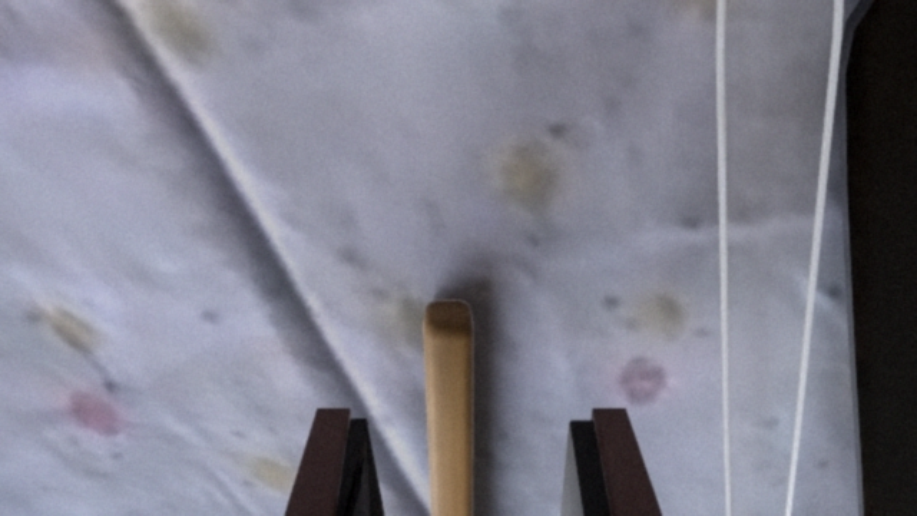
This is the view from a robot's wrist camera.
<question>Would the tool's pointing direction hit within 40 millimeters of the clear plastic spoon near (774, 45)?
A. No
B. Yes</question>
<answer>A</answer>
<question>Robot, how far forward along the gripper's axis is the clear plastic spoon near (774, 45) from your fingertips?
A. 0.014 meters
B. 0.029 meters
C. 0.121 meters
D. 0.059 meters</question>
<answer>A</answer>
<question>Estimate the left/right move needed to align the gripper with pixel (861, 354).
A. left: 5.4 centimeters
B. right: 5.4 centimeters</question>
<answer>B</answer>
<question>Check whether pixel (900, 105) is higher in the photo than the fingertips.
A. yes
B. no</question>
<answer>A</answer>
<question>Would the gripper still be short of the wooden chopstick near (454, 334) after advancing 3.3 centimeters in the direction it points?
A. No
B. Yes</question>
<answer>A</answer>
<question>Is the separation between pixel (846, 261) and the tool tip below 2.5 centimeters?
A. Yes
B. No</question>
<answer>B</answer>
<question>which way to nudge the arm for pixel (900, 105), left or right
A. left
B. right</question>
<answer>B</answer>
